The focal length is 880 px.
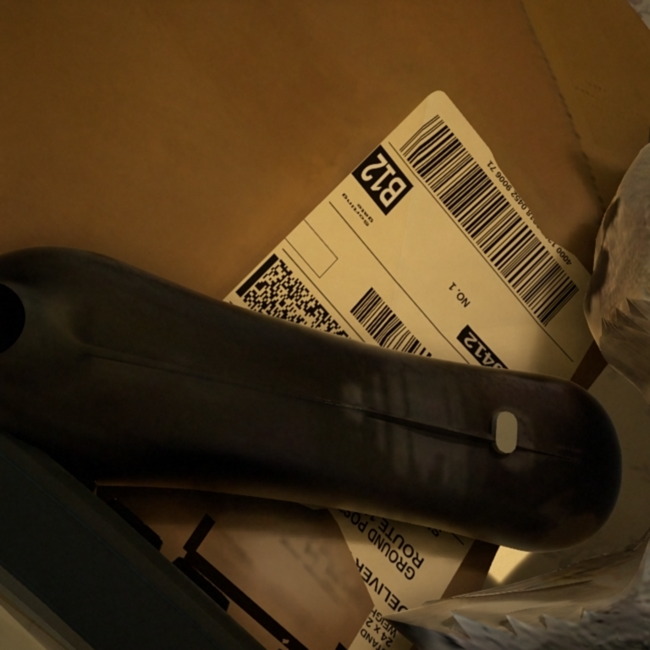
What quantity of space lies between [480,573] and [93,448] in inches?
5.12

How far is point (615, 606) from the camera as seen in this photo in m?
0.185

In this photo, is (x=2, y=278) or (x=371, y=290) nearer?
(x=2, y=278)

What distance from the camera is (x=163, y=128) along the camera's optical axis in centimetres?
24.4

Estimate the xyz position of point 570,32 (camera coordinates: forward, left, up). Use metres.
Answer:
(0.316, -0.089, 0.106)

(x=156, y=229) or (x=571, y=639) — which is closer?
(x=571, y=639)

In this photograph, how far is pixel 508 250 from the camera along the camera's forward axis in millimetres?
288

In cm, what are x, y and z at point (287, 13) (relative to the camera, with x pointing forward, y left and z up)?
(26.7, 1.1, 9.5)

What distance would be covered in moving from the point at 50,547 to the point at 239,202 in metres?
0.116

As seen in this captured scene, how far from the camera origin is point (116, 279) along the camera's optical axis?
190 millimetres

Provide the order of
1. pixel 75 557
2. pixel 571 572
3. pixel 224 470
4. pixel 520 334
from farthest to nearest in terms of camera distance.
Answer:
pixel 520 334, pixel 571 572, pixel 224 470, pixel 75 557

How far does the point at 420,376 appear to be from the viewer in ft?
0.756

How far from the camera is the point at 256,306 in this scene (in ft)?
0.789

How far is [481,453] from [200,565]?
7.8 cm

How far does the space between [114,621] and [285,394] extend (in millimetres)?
62

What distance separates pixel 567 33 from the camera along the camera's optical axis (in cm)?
31.5

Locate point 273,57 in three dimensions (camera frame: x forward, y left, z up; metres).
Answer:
(0.263, 0.015, 0.080)

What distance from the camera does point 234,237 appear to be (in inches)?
9.74

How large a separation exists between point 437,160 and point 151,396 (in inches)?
5.41

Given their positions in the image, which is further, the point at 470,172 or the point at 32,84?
the point at 470,172

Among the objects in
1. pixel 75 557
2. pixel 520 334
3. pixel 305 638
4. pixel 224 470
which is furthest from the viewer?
pixel 520 334

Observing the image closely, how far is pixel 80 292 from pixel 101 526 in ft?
0.158

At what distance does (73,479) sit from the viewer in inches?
6.96
